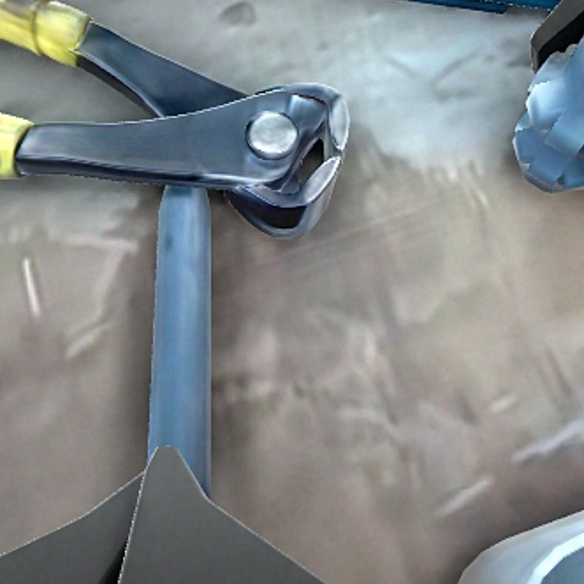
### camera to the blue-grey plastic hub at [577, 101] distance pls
0.151 m

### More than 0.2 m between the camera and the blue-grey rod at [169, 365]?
no

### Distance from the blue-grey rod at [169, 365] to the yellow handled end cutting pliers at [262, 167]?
0.042 m

